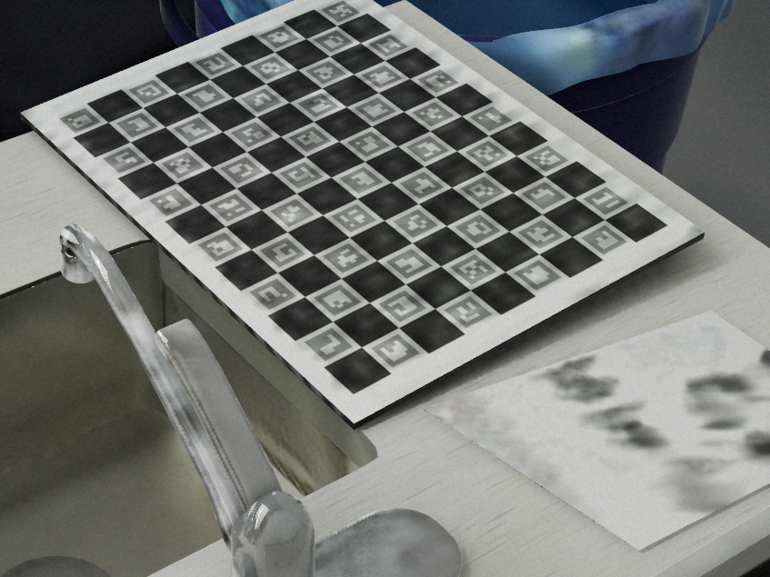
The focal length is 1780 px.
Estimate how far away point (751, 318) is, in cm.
117.6
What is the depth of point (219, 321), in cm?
117.7
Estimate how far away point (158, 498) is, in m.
1.23
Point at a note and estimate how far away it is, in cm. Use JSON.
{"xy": [637, 402], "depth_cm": 110.5}
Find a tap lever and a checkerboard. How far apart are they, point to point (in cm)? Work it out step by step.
Tap lever: at (199, 357), depth ≈ 90.7 cm
Checkerboard: at (348, 144), depth ≈ 127.6 cm
Gap in the image plane ≈ 17.3 cm
Depth gap = 127.6 − 90.7 = 36.9 cm
Distance = √(gap in the image plane² + depth gap²) = √(17.3² + 36.9²) = 40.8 cm
